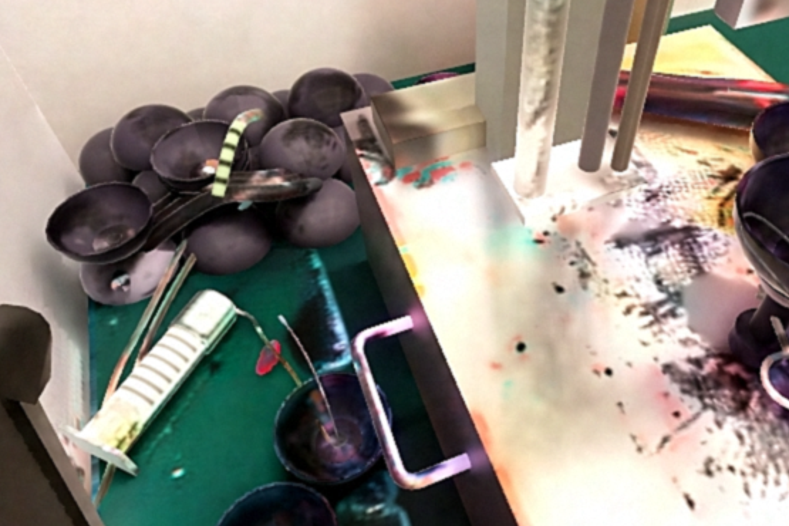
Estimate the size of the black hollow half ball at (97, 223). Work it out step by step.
Actual size: about 8.0 cm
Edge pixels: (47, 223), (153, 223)
Size in the image = 153 - 47 = 106 px
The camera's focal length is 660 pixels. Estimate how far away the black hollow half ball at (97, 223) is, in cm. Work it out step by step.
Distance = focal length * actual size / size in the image = 660 * 8.0 / 106 = 49.8 cm
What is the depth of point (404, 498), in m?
0.44
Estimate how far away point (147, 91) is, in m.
0.67
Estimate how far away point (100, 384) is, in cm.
48.9
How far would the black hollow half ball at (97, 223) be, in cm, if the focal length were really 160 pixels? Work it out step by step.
Distance = focal length * actual size / size in the image = 160 * 8.0 / 106 = 12.1 cm
